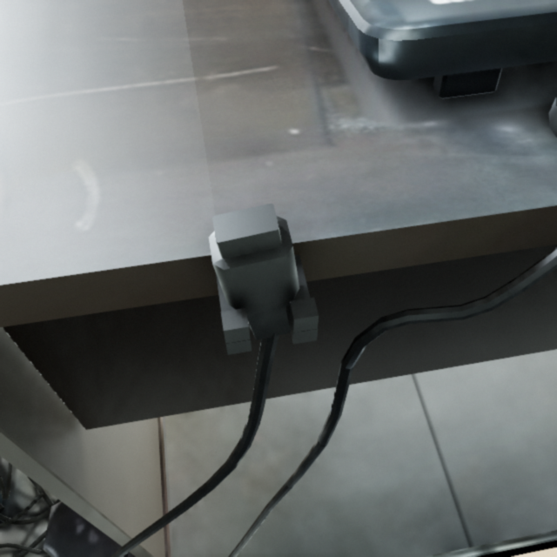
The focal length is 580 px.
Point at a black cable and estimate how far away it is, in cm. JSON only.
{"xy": [251, 431], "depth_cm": 28.4}
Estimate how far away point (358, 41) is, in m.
0.216
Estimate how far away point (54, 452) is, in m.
0.432
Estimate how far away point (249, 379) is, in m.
0.477
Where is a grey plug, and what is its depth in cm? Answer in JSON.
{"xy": [242, 234], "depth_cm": 16.1}
